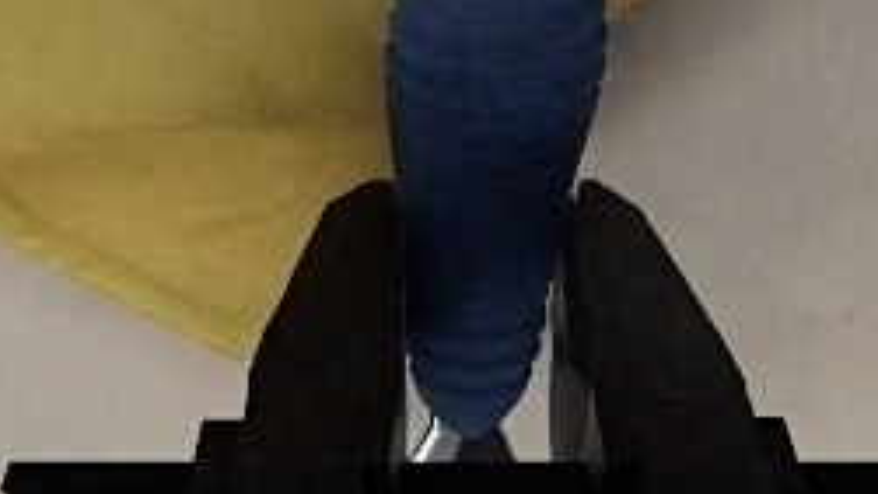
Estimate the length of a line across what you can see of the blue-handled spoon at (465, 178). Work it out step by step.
Real size ≈ 2.1 cm
Edge pixels: (396, 178), (572, 178)
Size in the image = 572 - 396 = 176 px
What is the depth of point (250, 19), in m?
0.13
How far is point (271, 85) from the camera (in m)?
0.14
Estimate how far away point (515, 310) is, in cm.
13.6
